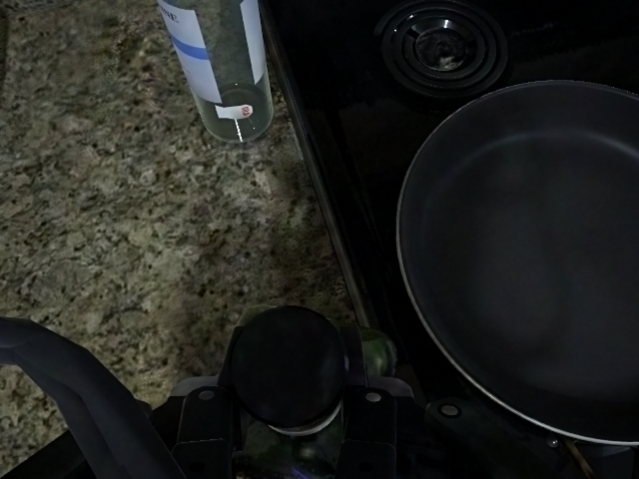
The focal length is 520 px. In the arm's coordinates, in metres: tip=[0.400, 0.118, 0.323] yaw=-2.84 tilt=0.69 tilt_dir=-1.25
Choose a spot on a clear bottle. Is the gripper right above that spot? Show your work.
Clear bottle: pixel (232, 96)
Spot straight below the gripper: (313, 405)
Gap right in the image: about -0.071 m
Gap up in the image: about 0.253 m
Image right, in the arm's axes = (cos(yaw), sin(yaw)) = (cos(-2.84), sin(-2.84)) = (-0.955, -0.297)
Image up, in the arm's axes = (-sin(yaw), cos(yaw)) = (0.297, -0.955)
Move = gap right * image right + gap up * image up = -0.071 * (-0.955, -0.297) + 0.253 * (0.297, -0.955) = (0.143, -0.221) m
New position = tip + move = (0.400, 0.118) + (0.143, -0.221) = (0.543, -0.103) m
Distance to move = sqrt(0.143^2 + (-0.221)^2) = 0.263 m
Lined up (within 0.02 m)? 0.263 >= 0.02, so no
